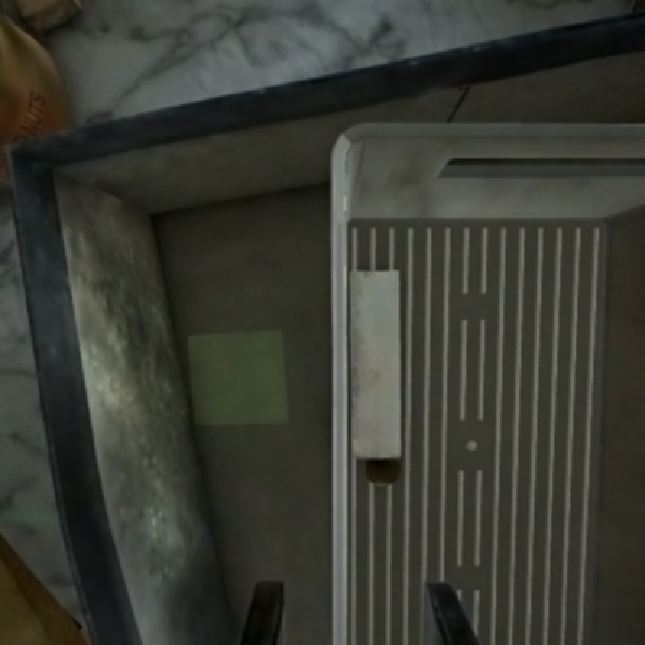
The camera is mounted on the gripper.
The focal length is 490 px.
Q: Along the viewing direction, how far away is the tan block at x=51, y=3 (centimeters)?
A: I'd say 24.4 cm.
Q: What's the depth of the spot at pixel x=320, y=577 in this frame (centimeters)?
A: Its depth is about 27.0 cm.
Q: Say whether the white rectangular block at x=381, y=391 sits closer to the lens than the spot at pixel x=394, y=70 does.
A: no
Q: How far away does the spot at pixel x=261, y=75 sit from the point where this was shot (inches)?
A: Maybe 10.2 in.
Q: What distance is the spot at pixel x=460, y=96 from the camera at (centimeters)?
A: Looks like 17.5 cm.
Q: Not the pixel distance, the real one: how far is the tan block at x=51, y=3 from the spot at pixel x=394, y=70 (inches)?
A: About 7.8 in apart.
